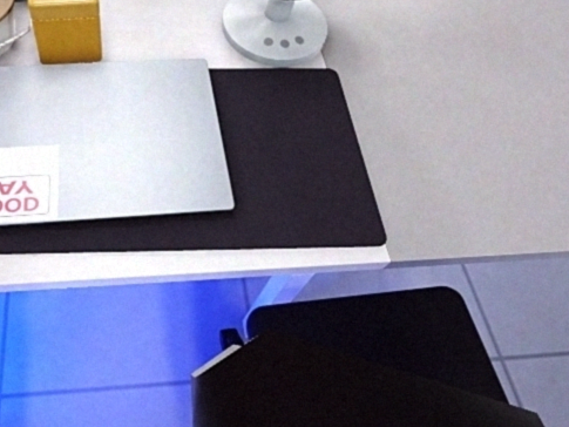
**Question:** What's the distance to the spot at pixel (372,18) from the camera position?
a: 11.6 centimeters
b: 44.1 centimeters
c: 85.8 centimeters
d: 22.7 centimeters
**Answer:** c

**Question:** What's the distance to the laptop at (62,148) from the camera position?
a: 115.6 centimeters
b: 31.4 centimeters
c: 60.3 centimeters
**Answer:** c

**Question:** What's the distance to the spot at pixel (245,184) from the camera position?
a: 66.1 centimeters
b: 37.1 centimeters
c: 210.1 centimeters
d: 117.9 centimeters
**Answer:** a

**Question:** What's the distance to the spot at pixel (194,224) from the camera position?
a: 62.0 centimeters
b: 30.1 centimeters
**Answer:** a

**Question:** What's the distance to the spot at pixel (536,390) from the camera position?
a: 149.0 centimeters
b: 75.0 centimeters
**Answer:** a

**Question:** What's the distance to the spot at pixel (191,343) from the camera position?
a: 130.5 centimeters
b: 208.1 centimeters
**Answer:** a

